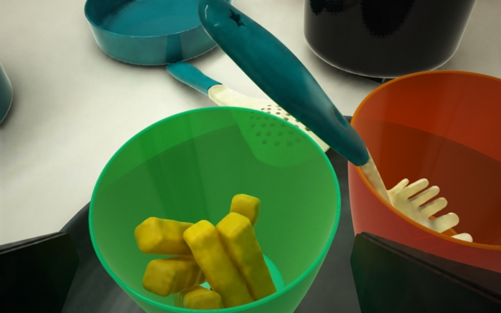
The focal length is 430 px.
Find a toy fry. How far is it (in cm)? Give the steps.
Location: (159, 274)
Edge pixels: (165, 258), (178, 292)
Size in the image = sqrt((178 - 165)^2 + (292 - 258)^2) = 36 px
Real size ≈ 1.3 cm
Distance = focal length * real size / size in the image = 430 * 1.3 / 36 = 15.5 cm
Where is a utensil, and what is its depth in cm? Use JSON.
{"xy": [267, 50], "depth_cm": 10.6}
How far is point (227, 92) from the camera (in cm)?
25.4
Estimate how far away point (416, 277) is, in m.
0.07
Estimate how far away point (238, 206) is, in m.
0.18
